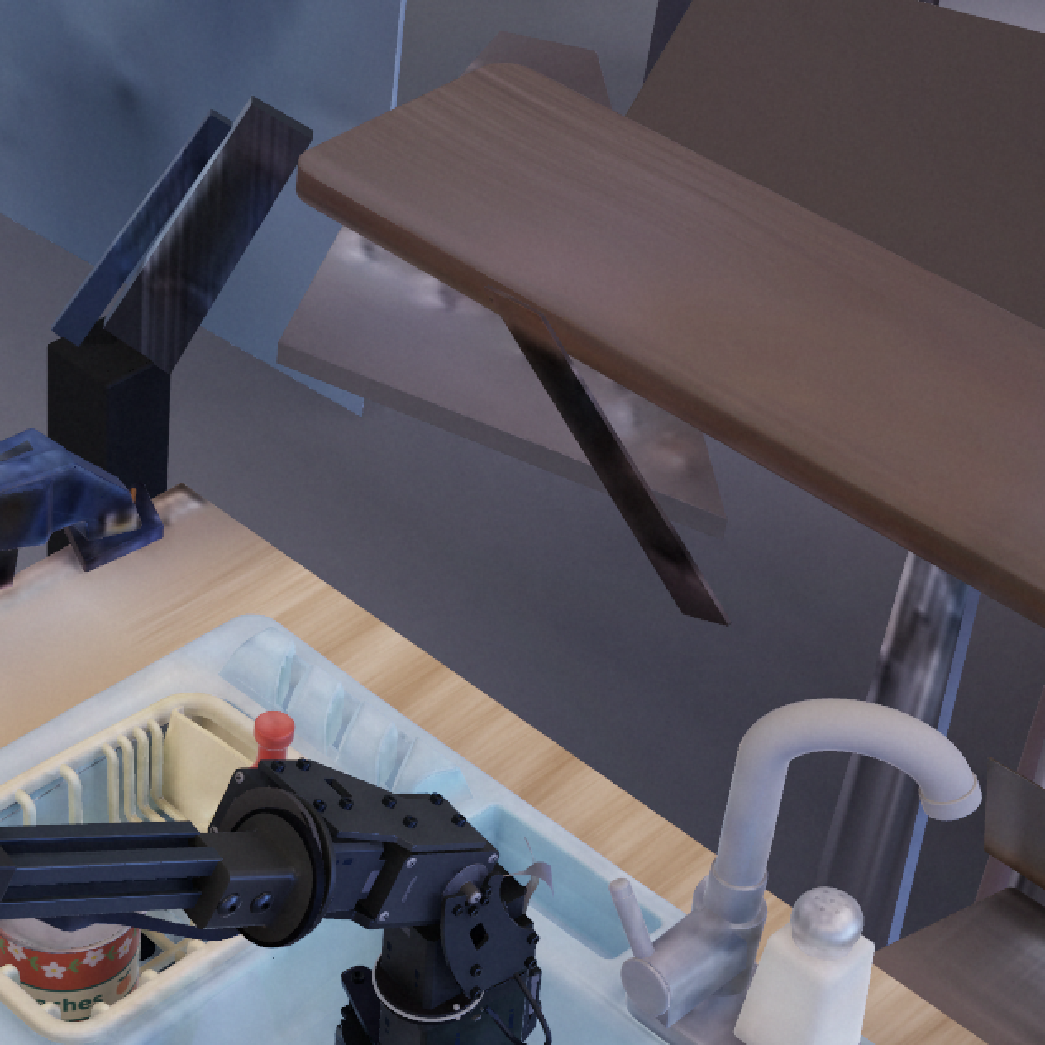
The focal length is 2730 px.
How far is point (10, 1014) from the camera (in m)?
1.079
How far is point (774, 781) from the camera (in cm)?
101.3
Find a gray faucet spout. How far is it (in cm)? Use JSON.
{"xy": [748, 849], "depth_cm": 103.5}
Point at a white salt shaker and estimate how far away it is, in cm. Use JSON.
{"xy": [822, 982], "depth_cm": 101.6}
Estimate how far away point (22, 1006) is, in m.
1.071
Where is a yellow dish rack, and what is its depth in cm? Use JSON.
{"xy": [207, 736], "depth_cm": 119.6}
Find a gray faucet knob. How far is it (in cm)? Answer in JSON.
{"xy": [634, 974], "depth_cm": 104.7}
